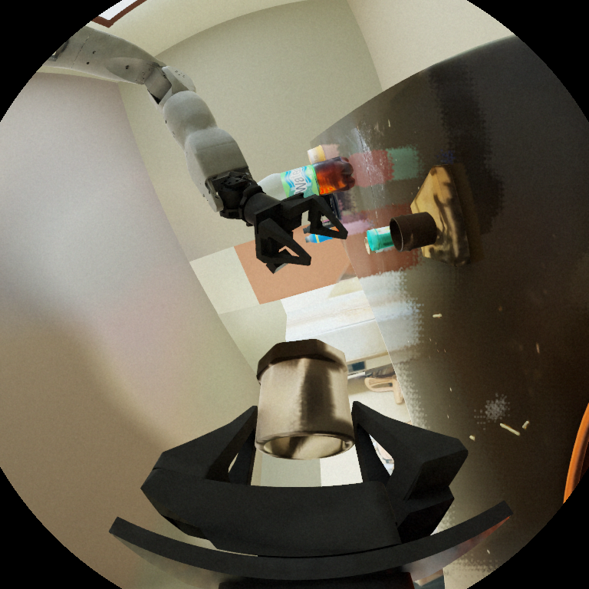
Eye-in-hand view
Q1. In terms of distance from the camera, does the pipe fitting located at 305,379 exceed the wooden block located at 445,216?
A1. No

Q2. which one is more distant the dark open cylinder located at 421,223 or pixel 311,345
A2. The dark open cylinder located at 421,223

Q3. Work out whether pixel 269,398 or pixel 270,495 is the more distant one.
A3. Pixel 269,398

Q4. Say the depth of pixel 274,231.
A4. 0.290 m

